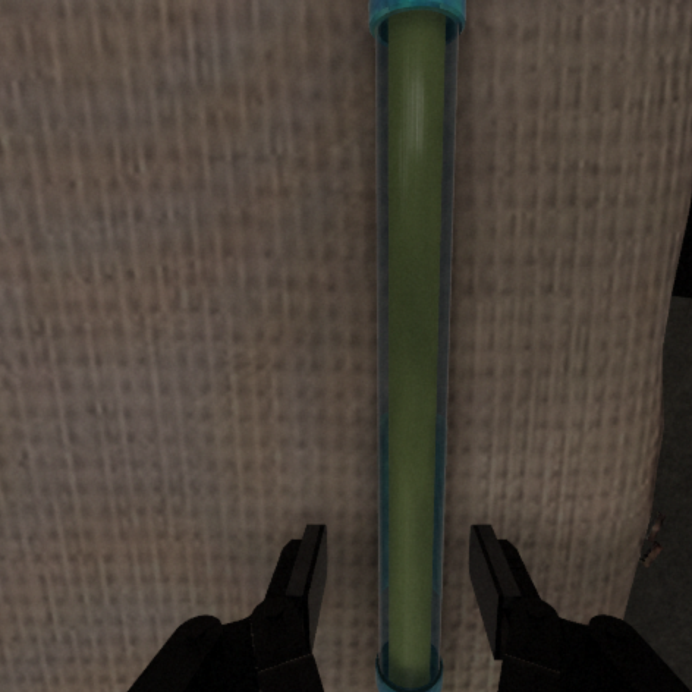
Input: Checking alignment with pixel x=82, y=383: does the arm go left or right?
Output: Left
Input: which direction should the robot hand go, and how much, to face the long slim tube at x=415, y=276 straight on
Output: 0.5cm to the right, then 9.8cm up
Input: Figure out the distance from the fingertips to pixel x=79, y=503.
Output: 14.5cm
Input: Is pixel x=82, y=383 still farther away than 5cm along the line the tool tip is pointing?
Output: No
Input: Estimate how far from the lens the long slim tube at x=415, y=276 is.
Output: 14.7cm
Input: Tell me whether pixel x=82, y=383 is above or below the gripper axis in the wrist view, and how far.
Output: 5.3cm up
